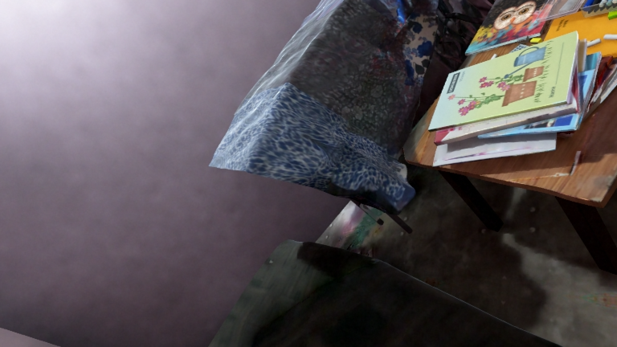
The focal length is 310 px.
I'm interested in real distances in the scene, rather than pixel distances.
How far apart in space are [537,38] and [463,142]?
331mm

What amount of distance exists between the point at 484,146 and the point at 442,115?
11.8 centimetres

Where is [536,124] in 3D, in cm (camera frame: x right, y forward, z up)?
(38.5, 52.5, 8.2)

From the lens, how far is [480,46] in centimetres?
86.9

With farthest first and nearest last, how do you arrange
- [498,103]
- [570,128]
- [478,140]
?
[478,140]
[498,103]
[570,128]

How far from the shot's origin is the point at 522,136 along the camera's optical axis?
1.833 ft

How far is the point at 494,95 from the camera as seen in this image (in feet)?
1.984

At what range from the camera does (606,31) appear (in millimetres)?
609

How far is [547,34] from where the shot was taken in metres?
0.716

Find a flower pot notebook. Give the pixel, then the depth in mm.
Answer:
[541, 75], 552 mm

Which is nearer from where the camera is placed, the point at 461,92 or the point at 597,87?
the point at 597,87

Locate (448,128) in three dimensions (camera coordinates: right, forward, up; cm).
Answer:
(29.5, 65.3, 9.4)

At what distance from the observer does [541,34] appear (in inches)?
29.10

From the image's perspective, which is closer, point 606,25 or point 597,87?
point 597,87

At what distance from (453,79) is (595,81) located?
257 mm

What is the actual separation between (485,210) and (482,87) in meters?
0.447

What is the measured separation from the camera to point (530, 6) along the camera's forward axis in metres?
0.819

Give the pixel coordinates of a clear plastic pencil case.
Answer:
(568, 6)

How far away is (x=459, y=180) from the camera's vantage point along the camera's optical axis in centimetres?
86.1
